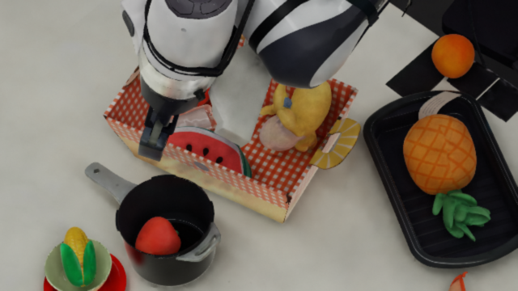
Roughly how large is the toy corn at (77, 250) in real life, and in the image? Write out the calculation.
Real size ~ 7.5 cm
Edges: (74, 226), (82, 286)
Size in pixels = sqrt((82 - 74)**2 + (286 - 226)**2) = 61 px
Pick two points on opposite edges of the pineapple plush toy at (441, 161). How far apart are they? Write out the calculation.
Real size ~ 18.1 cm
Edges: (426, 101), (461, 237)
Size in pixels = sqrt((461 - 426)**2 + (237 - 101)**2) = 140 px
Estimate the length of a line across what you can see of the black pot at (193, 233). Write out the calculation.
Real size ~ 11.3 cm
Edges: (120, 233), (203, 191)
Size in pixels = sqrt((203 - 120)**2 + (233 - 191)**2) = 93 px
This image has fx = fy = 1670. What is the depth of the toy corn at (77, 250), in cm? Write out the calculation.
Distance = focal length * real size / size in pixels = 1670 * 7.5 / 61 = 205.3 cm
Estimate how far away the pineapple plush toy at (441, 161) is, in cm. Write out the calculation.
Distance = focal length * real size / size in pixels = 1670 * 18.1 / 140 = 215.9 cm
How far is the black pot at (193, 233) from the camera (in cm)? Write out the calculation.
Distance = focal length * real size / size in pixels = 1670 * 11.3 / 93 = 202.9 cm
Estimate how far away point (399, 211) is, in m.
2.023
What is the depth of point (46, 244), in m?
2.060
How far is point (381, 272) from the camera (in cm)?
201.3
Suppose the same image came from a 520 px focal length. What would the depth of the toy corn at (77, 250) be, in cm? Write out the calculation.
Distance = focal length * real size / size in pixels = 520 * 7.5 / 61 = 63.9 cm
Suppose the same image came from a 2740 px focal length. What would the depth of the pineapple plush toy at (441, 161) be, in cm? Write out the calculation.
Distance = focal length * real size / size in pixels = 2740 * 18.1 / 140 = 354.2 cm
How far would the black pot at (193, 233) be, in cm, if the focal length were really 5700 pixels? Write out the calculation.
Distance = focal length * real size / size in pixels = 5700 * 11.3 / 93 = 692.6 cm
